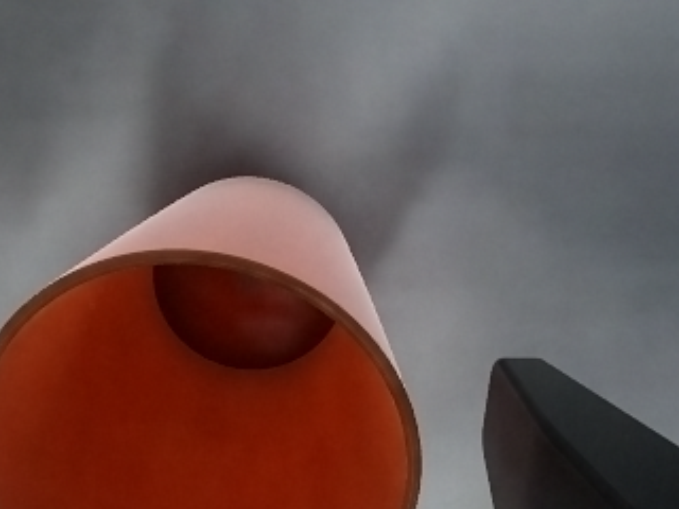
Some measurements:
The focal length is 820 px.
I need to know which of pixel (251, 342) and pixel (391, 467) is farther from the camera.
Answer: pixel (251, 342)
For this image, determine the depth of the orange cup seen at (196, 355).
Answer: 4.8 in
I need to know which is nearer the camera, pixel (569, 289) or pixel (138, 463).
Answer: pixel (138, 463)
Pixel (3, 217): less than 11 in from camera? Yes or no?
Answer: yes
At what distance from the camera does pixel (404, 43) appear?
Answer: 4.4 in
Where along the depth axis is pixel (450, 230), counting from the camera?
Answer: 4.7 in
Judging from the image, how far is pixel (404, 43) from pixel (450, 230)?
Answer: 1.1 in
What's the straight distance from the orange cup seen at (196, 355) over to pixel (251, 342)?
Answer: 0.3 in
